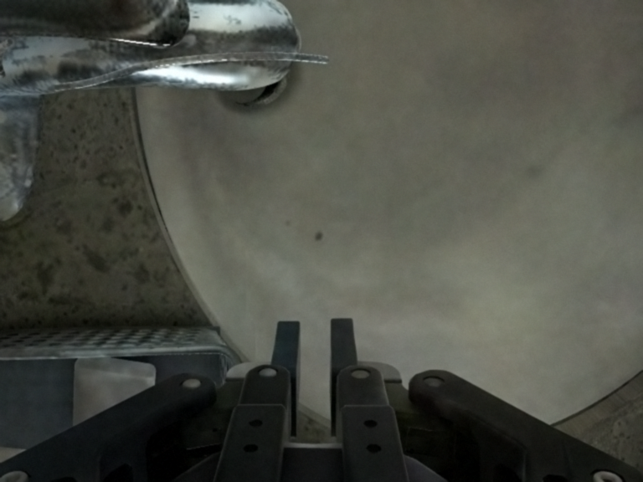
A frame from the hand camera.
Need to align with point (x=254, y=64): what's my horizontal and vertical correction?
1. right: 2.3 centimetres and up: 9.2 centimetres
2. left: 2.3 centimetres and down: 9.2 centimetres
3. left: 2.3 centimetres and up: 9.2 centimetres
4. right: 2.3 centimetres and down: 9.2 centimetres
3.
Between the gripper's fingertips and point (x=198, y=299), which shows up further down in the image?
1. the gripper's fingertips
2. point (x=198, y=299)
1.
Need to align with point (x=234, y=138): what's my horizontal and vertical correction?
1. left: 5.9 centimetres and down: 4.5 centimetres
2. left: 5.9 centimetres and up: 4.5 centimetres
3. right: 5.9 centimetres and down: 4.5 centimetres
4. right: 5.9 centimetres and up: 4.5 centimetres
2.
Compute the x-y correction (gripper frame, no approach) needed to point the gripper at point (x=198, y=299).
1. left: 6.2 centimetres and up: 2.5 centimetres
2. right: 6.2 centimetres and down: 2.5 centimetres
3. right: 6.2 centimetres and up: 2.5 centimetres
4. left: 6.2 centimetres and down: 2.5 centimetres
4.
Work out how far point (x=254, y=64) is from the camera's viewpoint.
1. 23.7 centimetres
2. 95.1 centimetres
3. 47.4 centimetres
1.
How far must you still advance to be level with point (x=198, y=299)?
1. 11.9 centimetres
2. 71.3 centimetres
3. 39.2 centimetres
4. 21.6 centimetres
1.
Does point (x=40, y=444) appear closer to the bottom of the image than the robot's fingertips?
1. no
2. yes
2.
